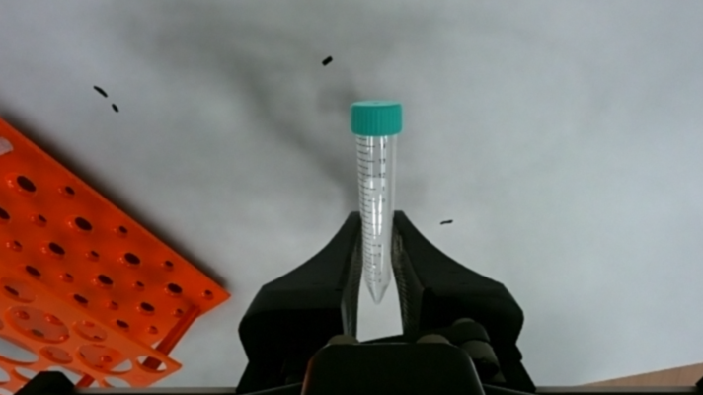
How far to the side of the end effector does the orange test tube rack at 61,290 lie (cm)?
For the orange test tube rack at 61,290: 24.4cm to the left.
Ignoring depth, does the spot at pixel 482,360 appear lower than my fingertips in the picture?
Yes.
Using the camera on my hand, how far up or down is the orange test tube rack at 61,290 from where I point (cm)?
Approximately 7.5cm down.
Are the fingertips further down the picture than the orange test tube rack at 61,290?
No.
